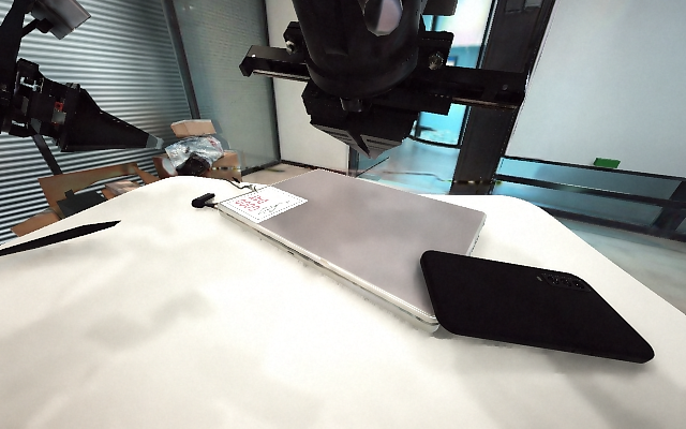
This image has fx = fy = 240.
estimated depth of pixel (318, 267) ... 24 centimetres
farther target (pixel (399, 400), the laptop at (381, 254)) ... the laptop at (381, 254)
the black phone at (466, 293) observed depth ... 19 centimetres
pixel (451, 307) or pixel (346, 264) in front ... pixel (451, 307)
